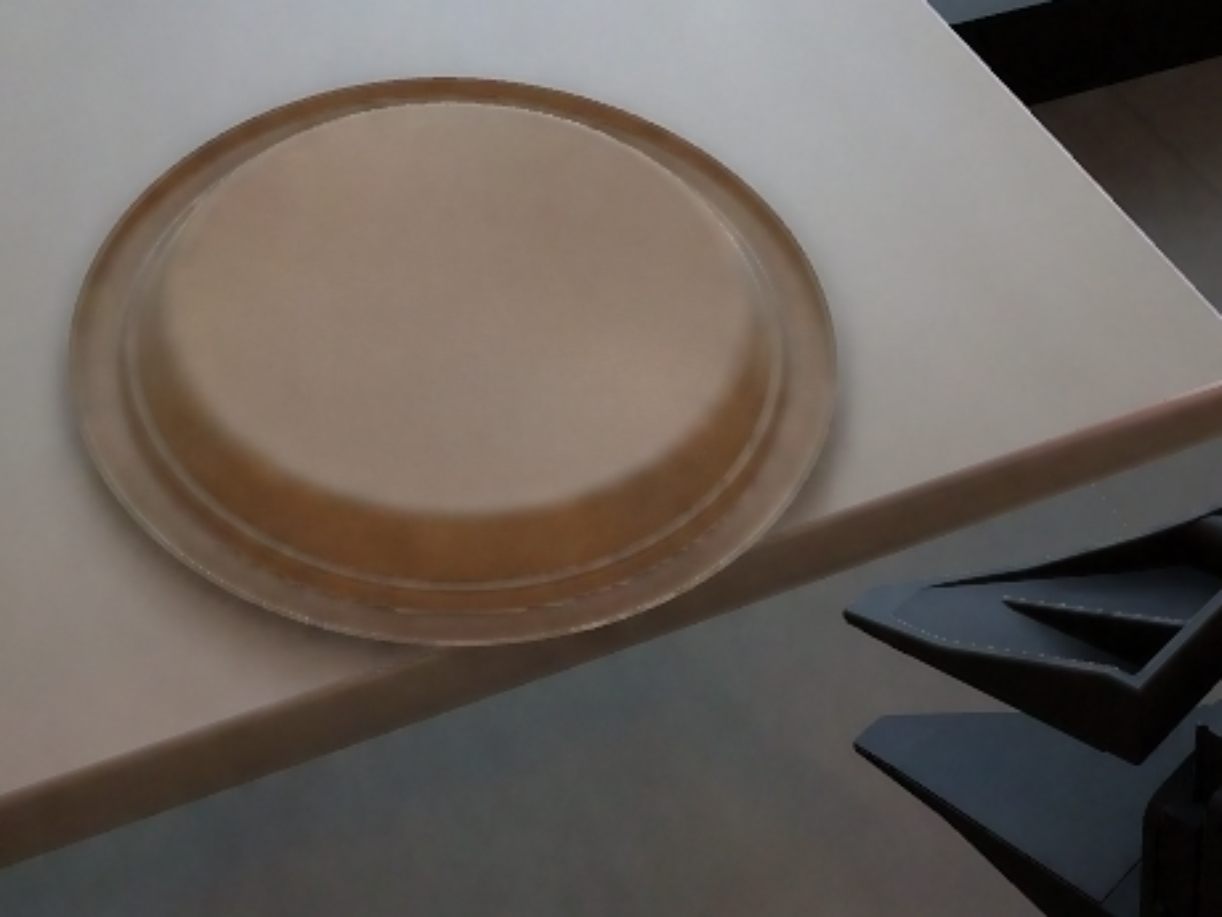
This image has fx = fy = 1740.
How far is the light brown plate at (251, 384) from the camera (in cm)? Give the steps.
Physical size: about 22.9 cm
Edges: (69, 361), (836, 361)
Size in the image = 836 - 69 = 767 px
Depth = focal length * physical size / size in the image = 1740 * 22.9 / 767 = 52.0 cm
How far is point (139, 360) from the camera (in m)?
0.504
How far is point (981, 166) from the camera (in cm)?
59.8
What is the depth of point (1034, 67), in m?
1.777
